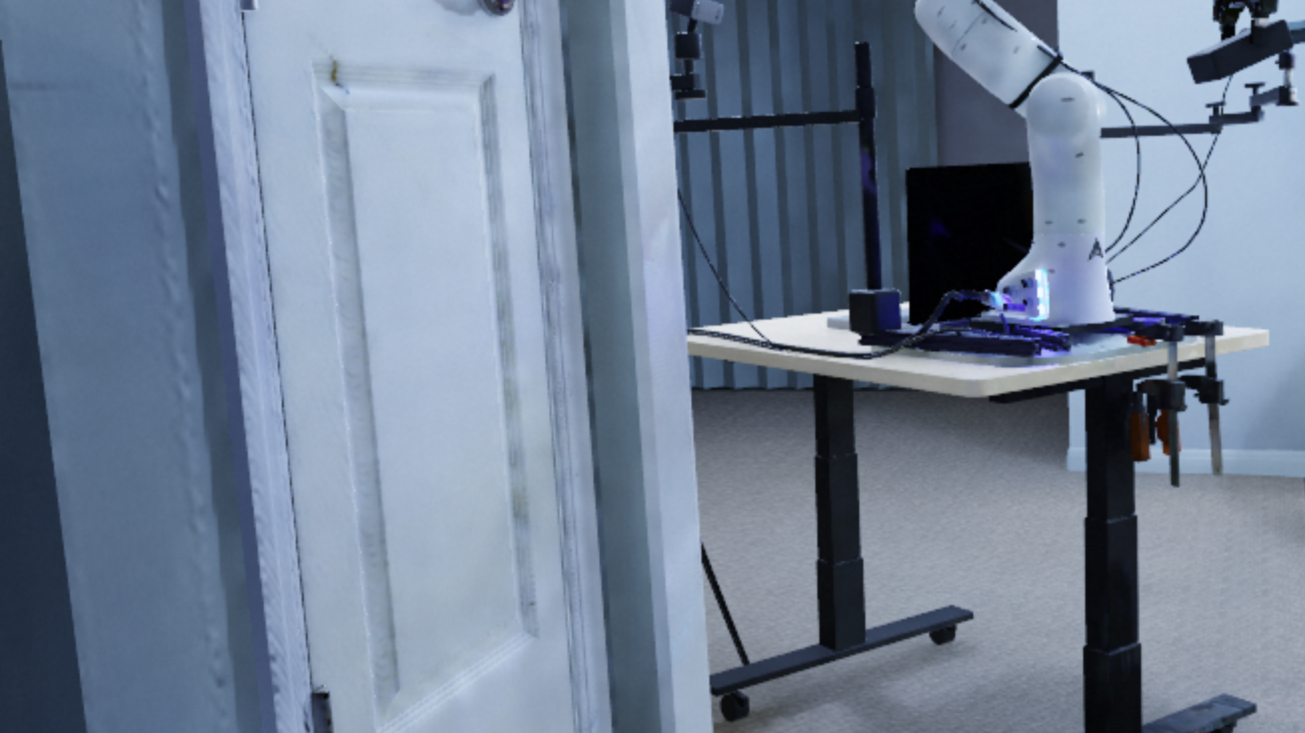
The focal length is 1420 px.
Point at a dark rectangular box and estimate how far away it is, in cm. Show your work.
Pixel: (1224, 62)
Endpoints: (1191, 73), (1288, 30)
Size in the image = sqrt((1288 - 1191)^2 + (73 - 30)^2) = 106 px
Actual size ≈ 15.9 cm
Distance from the camera = focal length * actual size / size in the image = 1420 * 15.9 / 106 = 213.0 cm
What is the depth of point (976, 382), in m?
1.986
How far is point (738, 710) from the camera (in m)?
2.687
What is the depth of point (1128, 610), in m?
2.287
